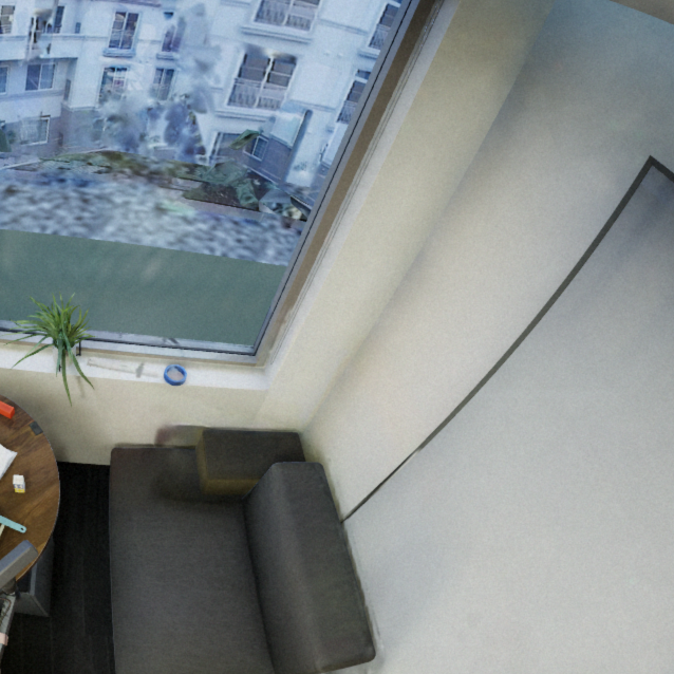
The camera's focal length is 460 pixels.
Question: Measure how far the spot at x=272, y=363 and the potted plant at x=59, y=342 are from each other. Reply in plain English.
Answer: In the real scene, the spot at x=272, y=363 and the potted plant at x=59, y=342 are separated by 0.89m, point to point.

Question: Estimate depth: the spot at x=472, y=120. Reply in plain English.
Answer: The picture puts the spot at x=472, y=120 at a depth of 1.30m.

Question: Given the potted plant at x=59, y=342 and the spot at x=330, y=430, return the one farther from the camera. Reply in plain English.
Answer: From the camera's viewpoint, the farther of the potted plant at x=59, y=342 and the spot at x=330, y=430 is the spot at x=330, y=430.

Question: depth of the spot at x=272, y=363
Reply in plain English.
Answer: The z-distance from the camera to the spot at x=272, y=363 is 1.94m.

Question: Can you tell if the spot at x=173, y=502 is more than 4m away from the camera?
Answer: Nope.

